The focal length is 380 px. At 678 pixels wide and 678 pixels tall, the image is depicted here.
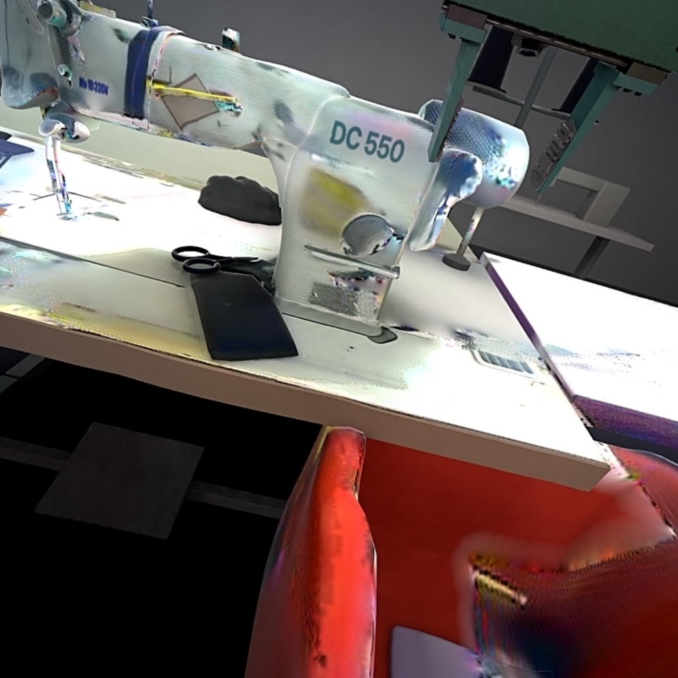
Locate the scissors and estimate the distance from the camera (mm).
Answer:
(179, 258), 468 mm

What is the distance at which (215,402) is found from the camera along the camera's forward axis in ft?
4.422

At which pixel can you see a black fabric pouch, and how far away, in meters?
(238, 310), 0.413 meters

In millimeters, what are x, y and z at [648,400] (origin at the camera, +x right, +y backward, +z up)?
(419, -513, -83)

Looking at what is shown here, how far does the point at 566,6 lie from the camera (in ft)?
0.695

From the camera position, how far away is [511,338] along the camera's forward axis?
56.5 centimetres

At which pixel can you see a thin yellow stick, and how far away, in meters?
(220, 98), 0.375 meters

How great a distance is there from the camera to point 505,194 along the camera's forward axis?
401 mm

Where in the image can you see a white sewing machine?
(340,211)

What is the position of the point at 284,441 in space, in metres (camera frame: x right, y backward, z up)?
(-0.185, -1.285, -0.345)

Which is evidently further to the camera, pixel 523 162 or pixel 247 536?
pixel 247 536

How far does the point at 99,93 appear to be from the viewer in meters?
0.390

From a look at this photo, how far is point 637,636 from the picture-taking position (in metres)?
0.416

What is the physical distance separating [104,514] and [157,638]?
273 millimetres

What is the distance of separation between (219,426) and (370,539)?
1.082 m

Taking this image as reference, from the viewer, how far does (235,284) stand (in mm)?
460

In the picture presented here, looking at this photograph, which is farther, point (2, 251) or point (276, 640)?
point (2, 251)

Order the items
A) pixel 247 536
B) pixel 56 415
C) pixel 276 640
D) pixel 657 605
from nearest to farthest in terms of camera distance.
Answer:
1. pixel 276 640
2. pixel 657 605
3. pixel 247 536
4. pixel 56 415

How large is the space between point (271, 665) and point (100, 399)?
1.166 m

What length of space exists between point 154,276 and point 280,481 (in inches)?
34.30

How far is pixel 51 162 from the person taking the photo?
46.1 centimetres
